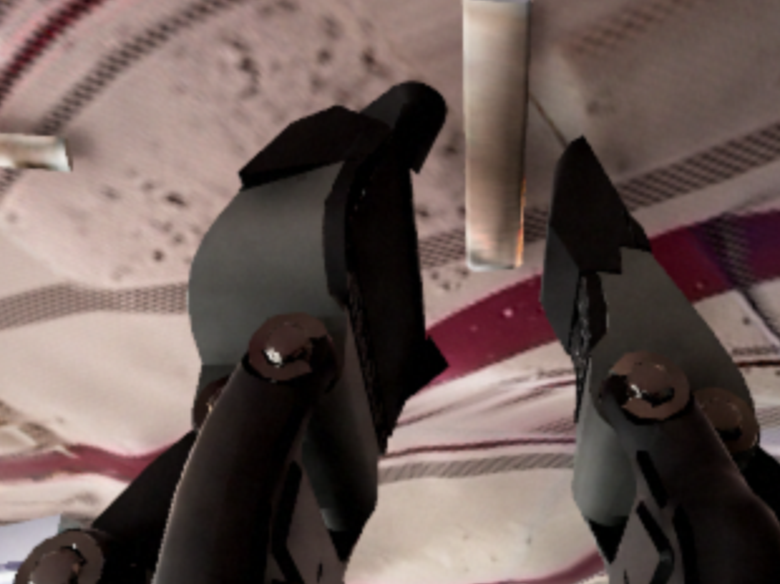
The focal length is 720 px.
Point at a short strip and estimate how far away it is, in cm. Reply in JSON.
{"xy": [489, 167], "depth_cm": 13.5}
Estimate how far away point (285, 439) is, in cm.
7.4
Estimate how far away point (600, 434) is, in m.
0.087
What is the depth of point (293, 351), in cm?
7.8
